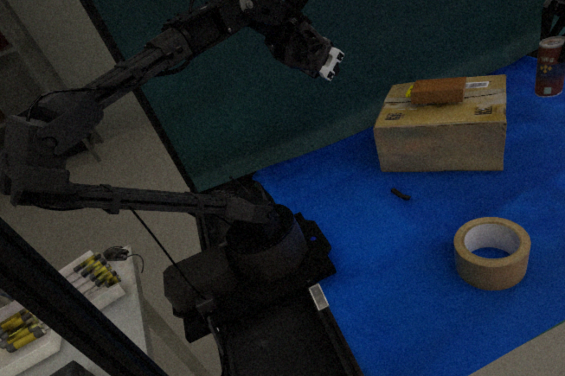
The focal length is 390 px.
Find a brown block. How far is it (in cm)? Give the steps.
Position in the image: (453, 93)
Edges: (410, 91), (465, 89)
Apparent span = sqrt((465 - 410)^2 + (91 - 89)^2) = 55 px
Actual span ≈ 10.8 cm
Depth = focal length * actual span / apparent span = 390 * 10.8 / 55 = 76.6 cm
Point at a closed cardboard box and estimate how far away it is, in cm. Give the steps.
Position in the image: (416, 149)
Edges: (374, 124), (506, 122)
Apparent span = sqrt((506 - 374)^2 + (124 - 122)^2) = 132 px
Actual span ≈ 25.1 cm
Depth = focal length * actual span / apparent span = 390 * 25.1 / 132 = 74.2 cm
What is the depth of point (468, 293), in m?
0.594
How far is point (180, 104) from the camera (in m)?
0.881
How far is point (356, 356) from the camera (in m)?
0.556
